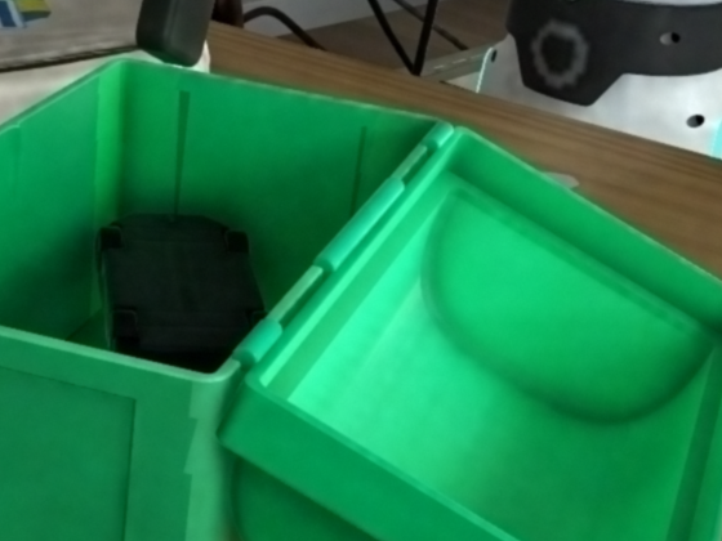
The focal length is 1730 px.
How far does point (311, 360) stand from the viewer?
28.3 centimetres

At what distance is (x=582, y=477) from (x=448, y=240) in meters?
0.060

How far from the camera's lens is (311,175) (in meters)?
0.383

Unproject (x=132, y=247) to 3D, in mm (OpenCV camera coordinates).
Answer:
(-49, -5, 369)

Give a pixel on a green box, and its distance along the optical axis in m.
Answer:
(484,374), 0.368 m

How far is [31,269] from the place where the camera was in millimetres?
358

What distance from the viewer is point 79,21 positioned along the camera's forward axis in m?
0.607

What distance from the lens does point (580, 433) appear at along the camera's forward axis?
1.190 ft

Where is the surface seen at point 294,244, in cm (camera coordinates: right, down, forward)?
(-1.5, -0.6, 38.8)

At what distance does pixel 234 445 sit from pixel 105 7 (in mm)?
394

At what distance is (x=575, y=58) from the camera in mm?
847

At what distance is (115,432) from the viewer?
26.1 cm

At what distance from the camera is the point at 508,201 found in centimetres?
37.1

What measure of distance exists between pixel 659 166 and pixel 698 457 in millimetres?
242
